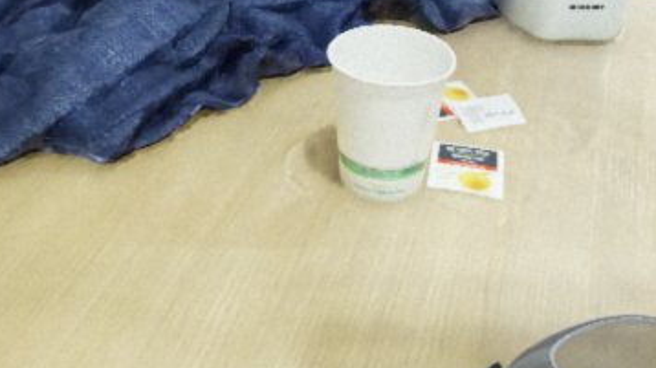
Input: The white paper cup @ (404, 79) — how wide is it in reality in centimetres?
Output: About 7 cm.
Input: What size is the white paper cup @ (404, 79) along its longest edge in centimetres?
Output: About 13 cm.
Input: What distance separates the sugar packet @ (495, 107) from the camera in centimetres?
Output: About 74 cm.
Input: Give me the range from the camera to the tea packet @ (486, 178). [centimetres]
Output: About 66 cm.
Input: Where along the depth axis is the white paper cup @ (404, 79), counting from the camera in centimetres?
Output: About 65 cm.
